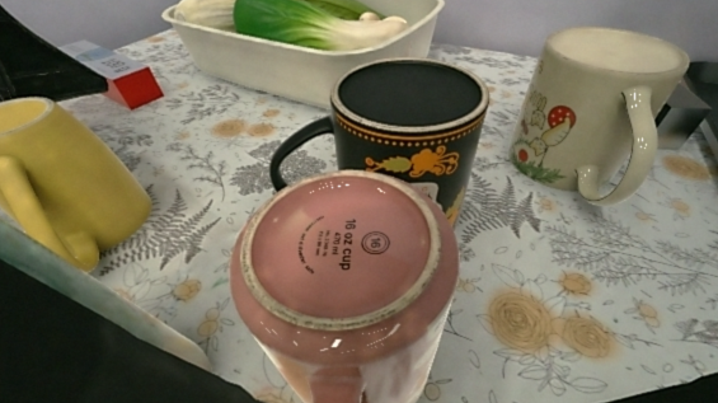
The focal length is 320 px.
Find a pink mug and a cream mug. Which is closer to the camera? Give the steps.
Pink mug: at (345, 248), depth ~ 11.8 cm
Cream mug: at (564, 144), depth ~ 26.9 cm
Depths: 11.8 < 26.9
Closer to the camera: pink mug
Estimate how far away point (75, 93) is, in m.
0.294
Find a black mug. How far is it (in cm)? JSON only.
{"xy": [371, 129], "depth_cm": 17.7}
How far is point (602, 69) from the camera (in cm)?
22.5
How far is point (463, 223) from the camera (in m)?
0.274
